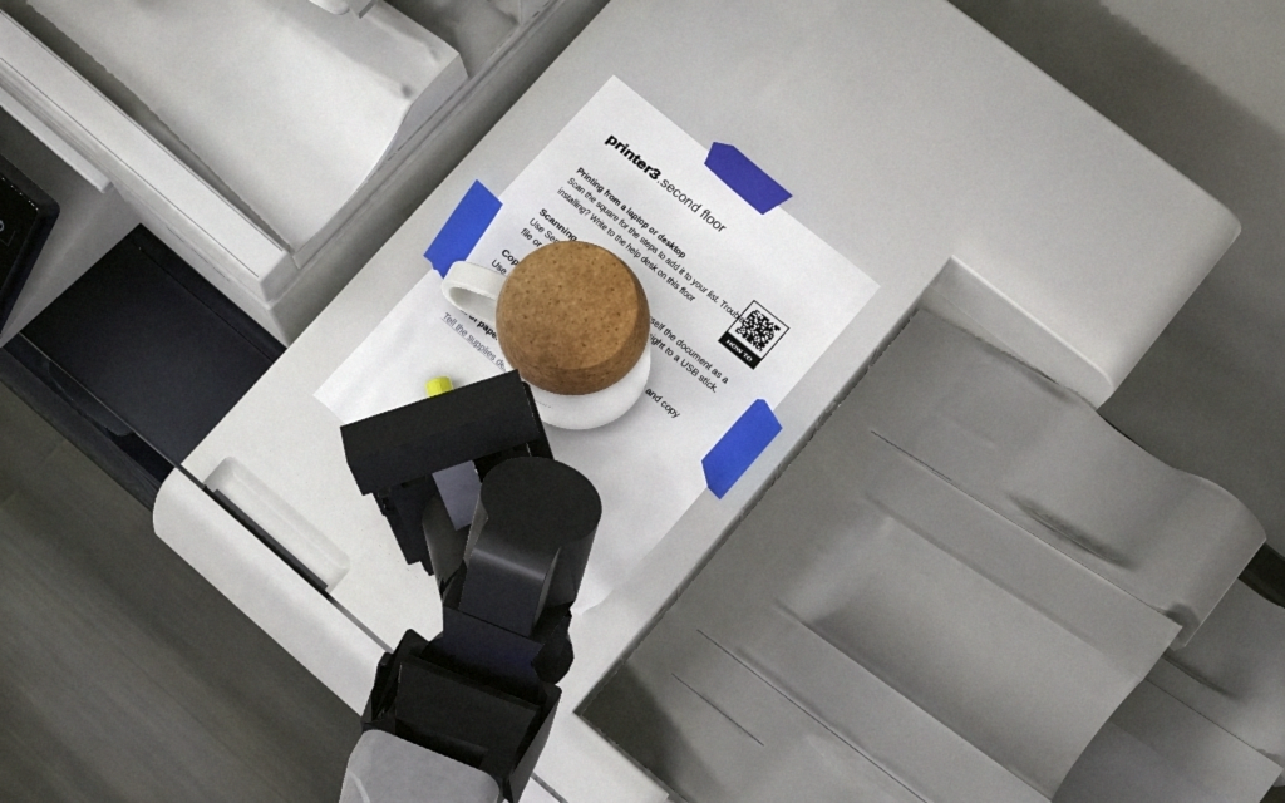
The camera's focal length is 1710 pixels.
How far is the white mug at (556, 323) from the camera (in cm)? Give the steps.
Actual size ≈ 8.9 cm
Opposite edges: (504, 365), (629, 267)
Apparent size = √((629 - 504)² + (365 - 267)²) = 159 px
Distance from the camera = focal length × actual size / apparent size = 1710 × 8.9 / 159 = 95.7 cm
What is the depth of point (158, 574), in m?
2.01
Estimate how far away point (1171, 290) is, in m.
1.06
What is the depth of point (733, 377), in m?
1.04
